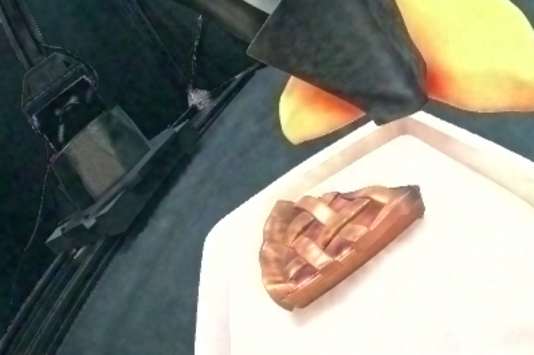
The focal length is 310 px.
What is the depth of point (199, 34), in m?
0.670
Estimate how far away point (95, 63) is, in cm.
53.2
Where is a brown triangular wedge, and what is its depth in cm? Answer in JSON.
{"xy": [326, 248], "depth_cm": 11.2}
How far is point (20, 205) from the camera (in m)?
0.370
